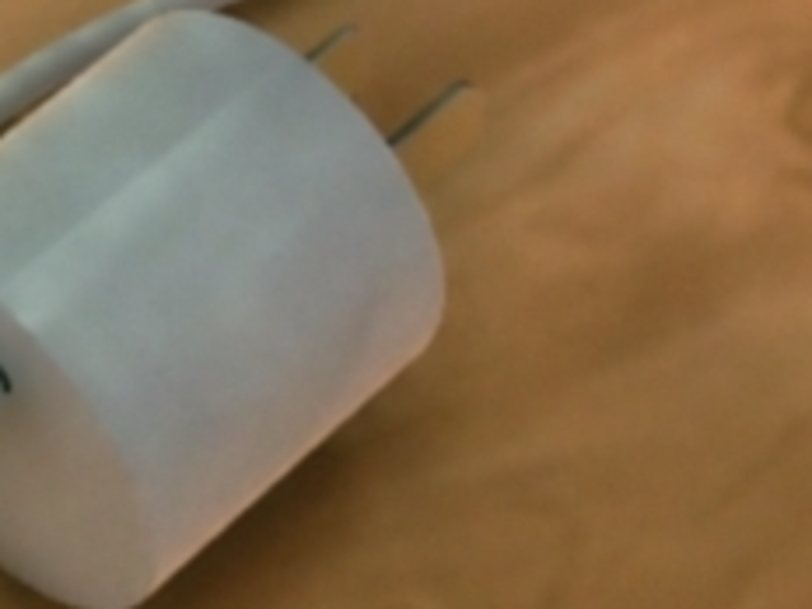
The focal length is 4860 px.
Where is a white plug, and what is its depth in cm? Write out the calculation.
Pixel: (260, 257)
Opposite edges: (6, 133), (300, 461)
Apparent size = sqrt((300 - 6)**2 + (461 - 133)**2) = 440 px
Physical size ~ 3.4 cm
Depth = focal length * physical size / apparent size = 4860 * 3.4 / 440 = 37.6 cm
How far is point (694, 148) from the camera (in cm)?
42.3
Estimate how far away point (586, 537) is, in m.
0.399
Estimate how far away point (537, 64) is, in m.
0.426
